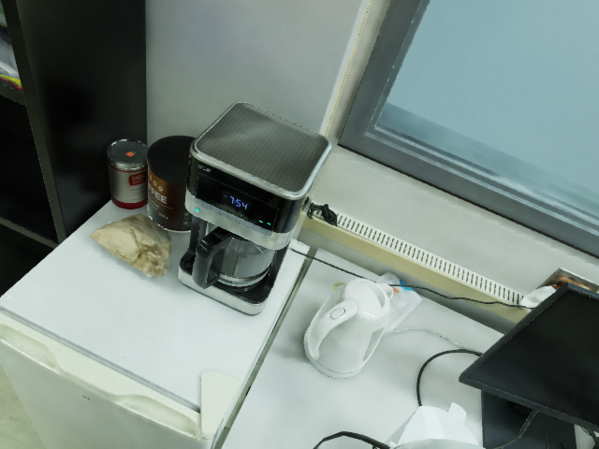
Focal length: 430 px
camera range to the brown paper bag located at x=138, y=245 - 906 millimeters
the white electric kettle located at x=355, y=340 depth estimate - 906 millimeters
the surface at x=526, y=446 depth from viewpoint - 1008 millimeters
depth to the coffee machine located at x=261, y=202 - 692 millimeters
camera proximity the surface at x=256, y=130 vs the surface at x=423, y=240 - the surface at x=256, y=130
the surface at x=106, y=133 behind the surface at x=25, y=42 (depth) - 290 millimeters
